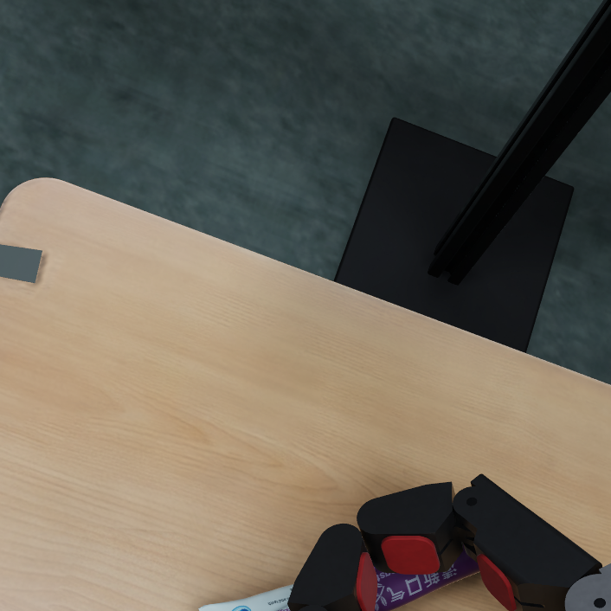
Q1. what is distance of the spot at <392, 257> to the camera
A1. 1476 millimetres.

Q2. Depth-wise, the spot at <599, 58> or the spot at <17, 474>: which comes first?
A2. The spot at <17, 474>.

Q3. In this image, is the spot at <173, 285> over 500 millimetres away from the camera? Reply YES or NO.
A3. YES.

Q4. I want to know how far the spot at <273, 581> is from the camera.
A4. 761 millimetres.

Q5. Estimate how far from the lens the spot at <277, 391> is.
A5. 801 millimetres.

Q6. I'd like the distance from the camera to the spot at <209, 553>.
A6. 761 millimetres.

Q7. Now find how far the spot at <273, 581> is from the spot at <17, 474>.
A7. 167 millimetres.

